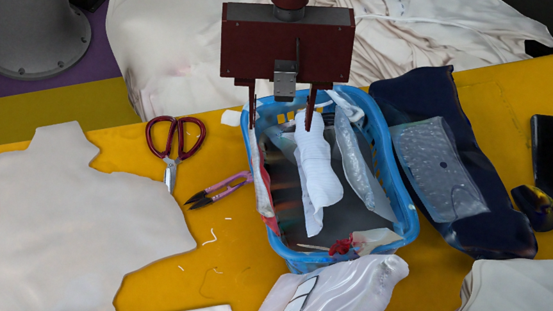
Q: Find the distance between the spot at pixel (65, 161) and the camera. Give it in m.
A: 1.52 m
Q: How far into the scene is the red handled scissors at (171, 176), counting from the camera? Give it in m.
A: 1.52 m
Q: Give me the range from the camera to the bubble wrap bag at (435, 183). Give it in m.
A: 1.45 m
